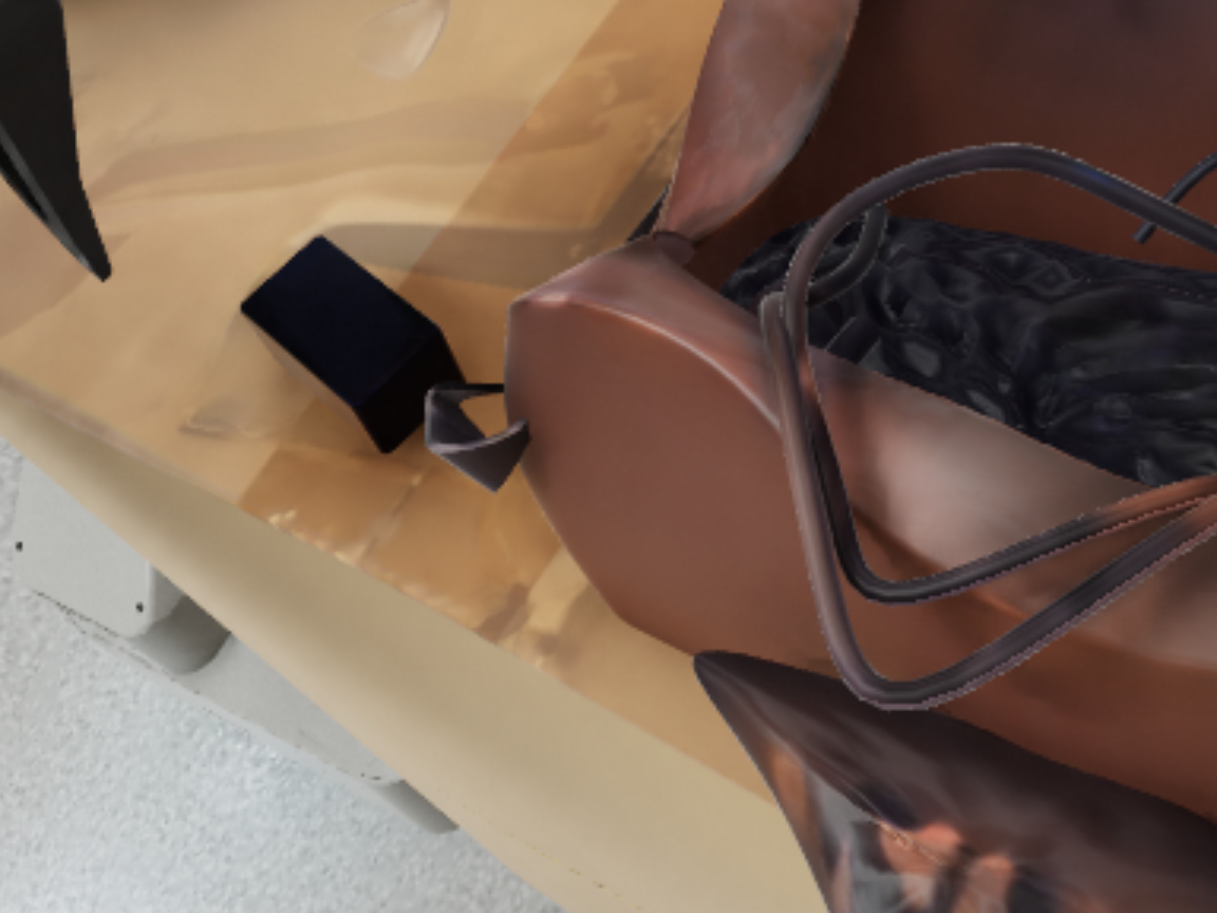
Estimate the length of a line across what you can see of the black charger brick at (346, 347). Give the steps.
True span ~ 3.8 cm
Opposite edges: (310, 389), (395, 293)
Span in pixels = sqrt((395 - 310)**2 + (389 - 293)**2) = 128 px
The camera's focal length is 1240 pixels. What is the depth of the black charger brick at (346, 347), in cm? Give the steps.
Depth = focal length * true span / span in pixels = 1240 * 3.8 / 128 = 36.8 cm
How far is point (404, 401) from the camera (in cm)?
35.6
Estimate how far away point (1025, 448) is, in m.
0.196
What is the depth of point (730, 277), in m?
0.323
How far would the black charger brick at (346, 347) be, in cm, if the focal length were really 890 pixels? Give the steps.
Depth = focal length * true span / span in pixels = 890 * 3.8 / 128 = 26.4 cm
